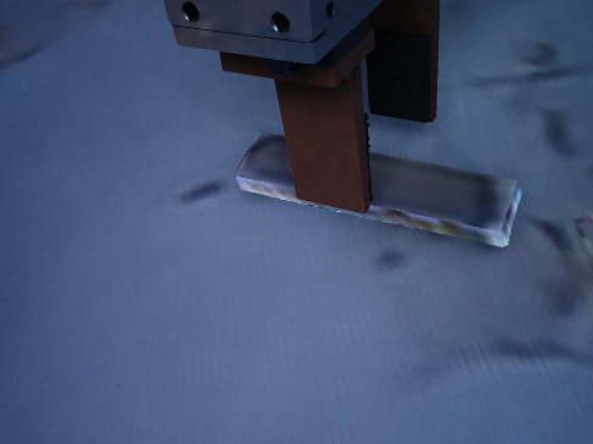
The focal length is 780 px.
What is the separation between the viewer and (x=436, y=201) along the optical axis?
0.278 m

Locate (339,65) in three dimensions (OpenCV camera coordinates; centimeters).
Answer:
(1.2, -4.2, 20.8)

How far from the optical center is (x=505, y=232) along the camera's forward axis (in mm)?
262

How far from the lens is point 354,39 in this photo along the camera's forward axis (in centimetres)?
21.3

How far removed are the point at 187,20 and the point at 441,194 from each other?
4.79 inches

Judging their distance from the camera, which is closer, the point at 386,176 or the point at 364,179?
the point at 364,179

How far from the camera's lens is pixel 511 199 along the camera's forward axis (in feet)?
0.903

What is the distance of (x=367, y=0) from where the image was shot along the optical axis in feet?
0.681

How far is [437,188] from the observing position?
11.19 inches

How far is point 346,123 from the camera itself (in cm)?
24.0

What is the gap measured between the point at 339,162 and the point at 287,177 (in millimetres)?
51

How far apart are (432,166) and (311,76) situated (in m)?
0.100

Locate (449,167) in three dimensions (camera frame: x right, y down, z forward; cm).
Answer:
(5.8, -2.1, 29.5)

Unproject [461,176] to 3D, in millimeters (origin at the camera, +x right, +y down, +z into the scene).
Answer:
(61, -17, 289)

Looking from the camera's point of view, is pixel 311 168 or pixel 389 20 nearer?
pixel 311 168

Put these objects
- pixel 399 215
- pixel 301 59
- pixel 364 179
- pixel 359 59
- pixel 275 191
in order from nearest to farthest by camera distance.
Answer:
pixel 301 59 → pixel 359 59 → pixel 364 179 → pixel 399 215 → pixel 275 191

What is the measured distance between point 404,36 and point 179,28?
0.361ft

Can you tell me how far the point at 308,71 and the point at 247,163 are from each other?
106 millimetres

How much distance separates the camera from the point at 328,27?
0.191 meters

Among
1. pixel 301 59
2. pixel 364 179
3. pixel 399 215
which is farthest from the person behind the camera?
pixel 399 215

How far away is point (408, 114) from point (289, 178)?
54 mm

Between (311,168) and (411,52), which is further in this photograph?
(411,52)

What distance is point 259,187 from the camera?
0.302m
